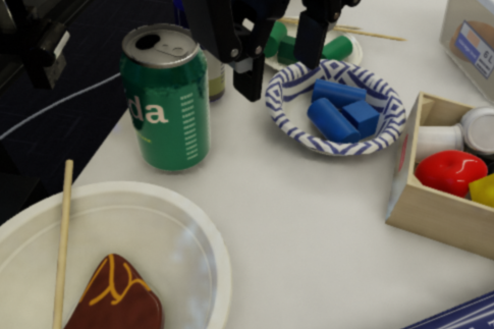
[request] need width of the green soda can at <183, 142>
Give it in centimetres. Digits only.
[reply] 6.4
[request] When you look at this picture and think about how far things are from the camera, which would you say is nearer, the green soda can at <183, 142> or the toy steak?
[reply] toy steak
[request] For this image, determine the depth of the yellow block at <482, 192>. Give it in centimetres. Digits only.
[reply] 31.8
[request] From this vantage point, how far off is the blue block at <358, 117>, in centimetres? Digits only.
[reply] 39.8
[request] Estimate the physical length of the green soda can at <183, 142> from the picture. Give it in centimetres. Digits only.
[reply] 12.5
